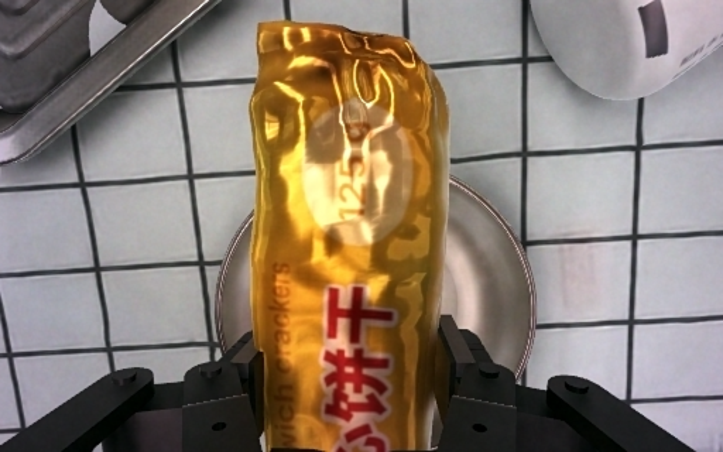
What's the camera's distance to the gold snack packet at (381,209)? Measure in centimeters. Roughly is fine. Roughly 10 cm
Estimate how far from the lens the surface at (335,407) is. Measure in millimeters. Roughly 118 mm
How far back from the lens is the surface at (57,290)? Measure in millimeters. Roughly 197 mm
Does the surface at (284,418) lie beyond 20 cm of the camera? No
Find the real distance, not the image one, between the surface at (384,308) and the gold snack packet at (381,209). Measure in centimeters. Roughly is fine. Roughly 3 cm
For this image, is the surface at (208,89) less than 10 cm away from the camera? No
